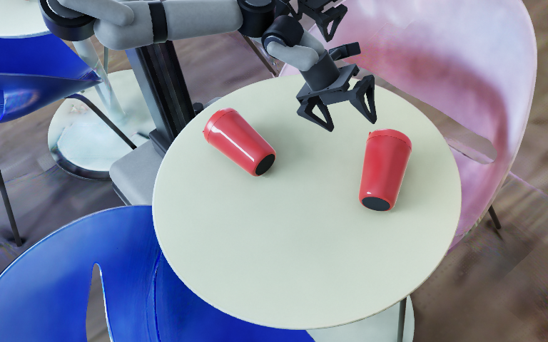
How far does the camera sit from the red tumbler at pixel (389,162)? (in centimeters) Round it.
104 cm

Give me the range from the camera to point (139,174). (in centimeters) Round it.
180 cm

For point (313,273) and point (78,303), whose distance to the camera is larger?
point (78,303)

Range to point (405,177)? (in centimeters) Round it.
111 cm

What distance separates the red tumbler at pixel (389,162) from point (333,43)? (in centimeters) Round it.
49 cm

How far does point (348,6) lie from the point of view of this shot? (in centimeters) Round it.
139 cm

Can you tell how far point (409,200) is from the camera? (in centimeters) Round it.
108 cm

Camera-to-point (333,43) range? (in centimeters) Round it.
143 cm

